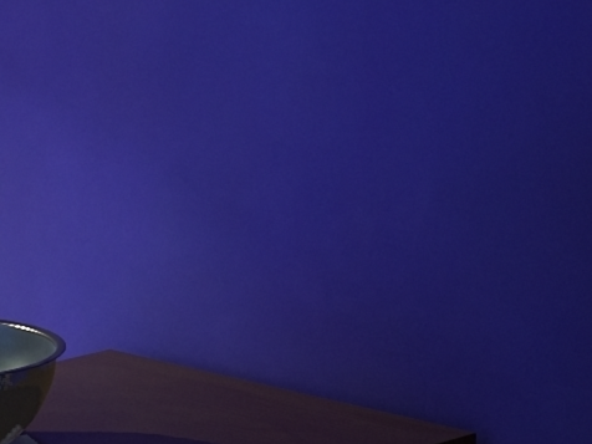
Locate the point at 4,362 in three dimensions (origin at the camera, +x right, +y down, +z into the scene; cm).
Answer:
(-20.6, 9.9, 244.4)

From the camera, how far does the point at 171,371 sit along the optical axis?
263.1 cm

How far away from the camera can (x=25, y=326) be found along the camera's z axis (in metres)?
2.433

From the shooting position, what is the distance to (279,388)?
2.581 meters

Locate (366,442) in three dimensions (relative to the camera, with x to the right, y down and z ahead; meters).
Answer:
(0.049, 0.154, 2.431)

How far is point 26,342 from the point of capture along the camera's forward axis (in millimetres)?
2431

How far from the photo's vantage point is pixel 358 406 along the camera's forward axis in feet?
8.307

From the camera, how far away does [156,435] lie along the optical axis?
2.442 metres

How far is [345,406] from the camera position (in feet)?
8.306

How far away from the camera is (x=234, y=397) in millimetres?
2554

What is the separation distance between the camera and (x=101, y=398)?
8.351 ft
